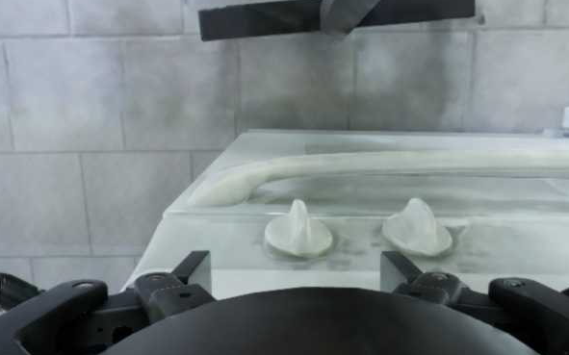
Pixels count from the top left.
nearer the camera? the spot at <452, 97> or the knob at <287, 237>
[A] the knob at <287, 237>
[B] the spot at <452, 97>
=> A
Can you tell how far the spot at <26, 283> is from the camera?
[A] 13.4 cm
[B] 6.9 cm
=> A
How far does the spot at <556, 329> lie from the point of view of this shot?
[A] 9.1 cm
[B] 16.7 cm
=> A
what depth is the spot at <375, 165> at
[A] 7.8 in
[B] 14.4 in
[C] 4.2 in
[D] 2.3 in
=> B
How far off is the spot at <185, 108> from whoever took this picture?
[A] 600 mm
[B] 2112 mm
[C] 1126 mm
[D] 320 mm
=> C
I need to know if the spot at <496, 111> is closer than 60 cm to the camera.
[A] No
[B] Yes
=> A
